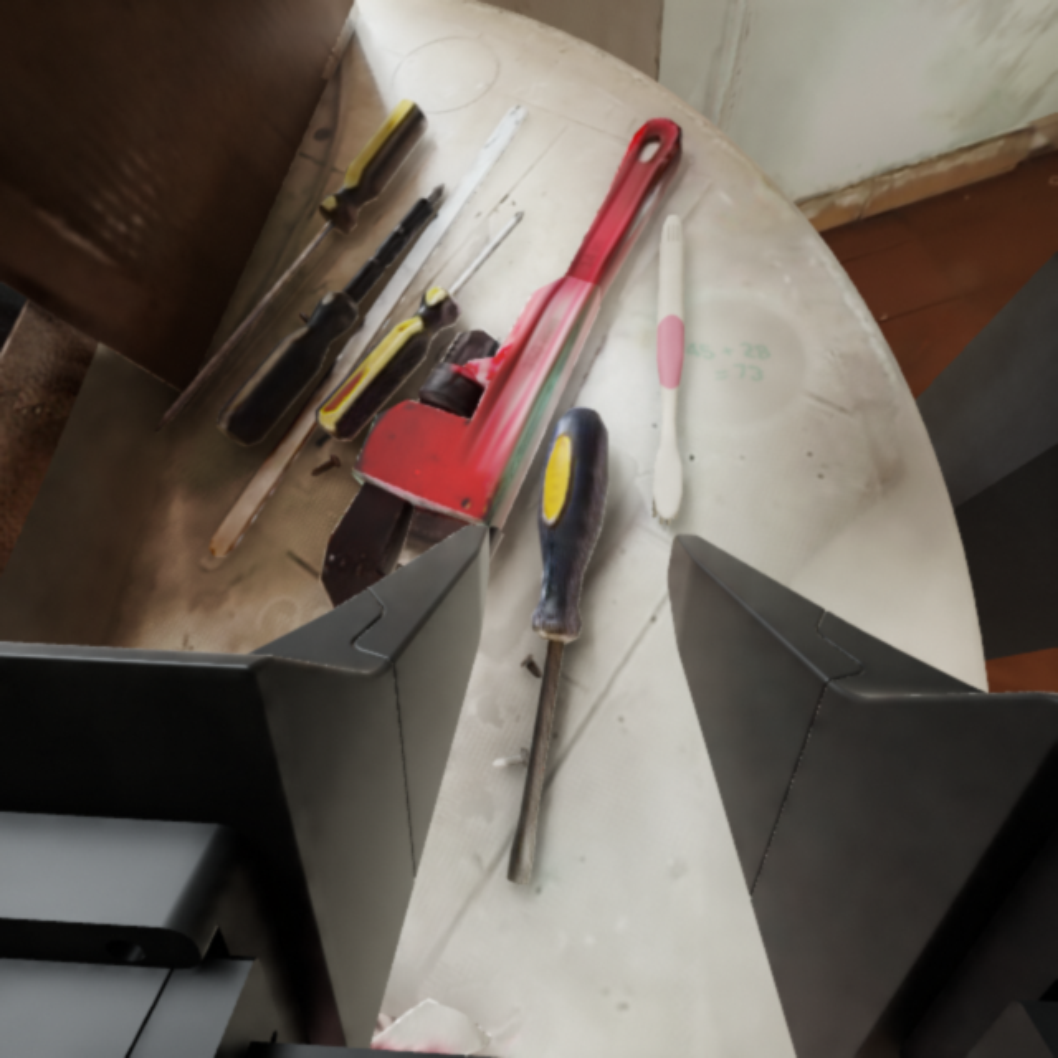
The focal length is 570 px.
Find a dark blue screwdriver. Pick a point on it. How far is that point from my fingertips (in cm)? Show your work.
Where the fingertips would meet: pixel (579, 556), depth ~ 11.0 cm
Dark blue screwdriver: pixel (577, 430), depth ~ 23.0 cm
Ahead = object depth - fingertip depth = 23.0 - 11.0 = 12.0 cm
Right of the fingertips ~ 1.0 cm
Down from the fingertips ~ -4.5 cm
Distance = sqrt(ahead**2 + right**2 + down**2) = sqrt(12.0**2 + 1.0**2 + (-4.5)**2) = 12.9 cm
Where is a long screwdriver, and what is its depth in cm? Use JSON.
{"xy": [407, 131], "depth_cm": 31.7}
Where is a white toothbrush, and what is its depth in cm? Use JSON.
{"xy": [670, 341], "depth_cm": 25.5}
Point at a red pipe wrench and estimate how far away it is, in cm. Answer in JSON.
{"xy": [405, 453], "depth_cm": 23.8}
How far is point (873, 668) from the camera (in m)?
0.061
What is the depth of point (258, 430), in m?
0.263
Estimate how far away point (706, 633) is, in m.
0.088
